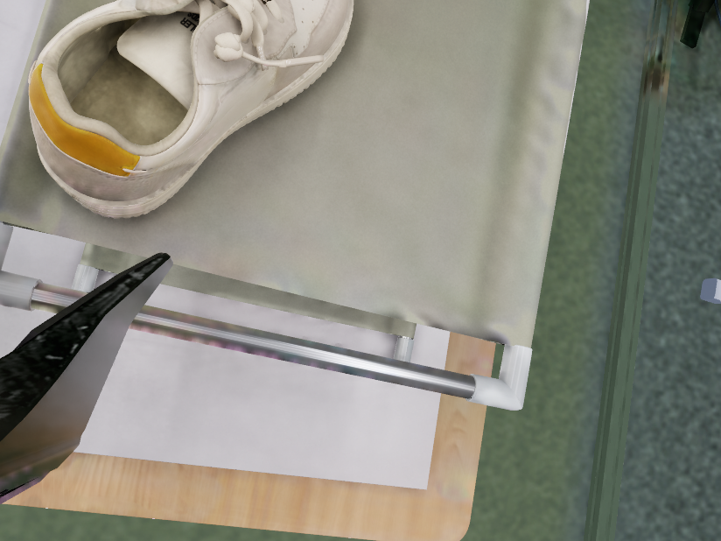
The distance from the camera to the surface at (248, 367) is 445 mm.
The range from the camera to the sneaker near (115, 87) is 243 mm.
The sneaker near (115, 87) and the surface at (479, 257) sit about 190 mm from each other.
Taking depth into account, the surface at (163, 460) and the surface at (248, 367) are 93 mm apart.
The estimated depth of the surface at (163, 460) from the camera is 423 mm.
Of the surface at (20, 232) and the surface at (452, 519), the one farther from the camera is the surface at (452, 519).
